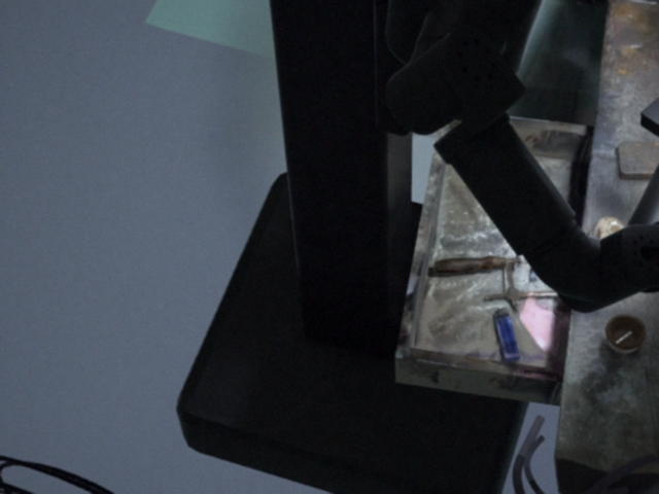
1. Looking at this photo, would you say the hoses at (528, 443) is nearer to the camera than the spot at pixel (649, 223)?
no
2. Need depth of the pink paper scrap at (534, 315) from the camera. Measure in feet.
7.7 feet
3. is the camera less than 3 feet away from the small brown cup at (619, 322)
no
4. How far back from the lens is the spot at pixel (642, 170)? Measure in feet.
7.7 feet
